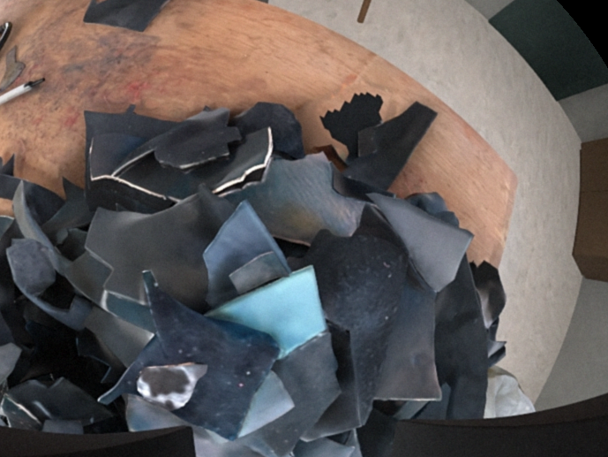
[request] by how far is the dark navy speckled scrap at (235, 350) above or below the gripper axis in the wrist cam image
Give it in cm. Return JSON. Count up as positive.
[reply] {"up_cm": 2.1}
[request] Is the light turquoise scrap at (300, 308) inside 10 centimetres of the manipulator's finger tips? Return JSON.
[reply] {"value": true}
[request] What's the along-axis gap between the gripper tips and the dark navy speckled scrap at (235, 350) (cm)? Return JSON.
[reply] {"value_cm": 2.9}
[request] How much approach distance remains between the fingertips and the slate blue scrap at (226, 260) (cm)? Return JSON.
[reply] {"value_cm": 2.6}
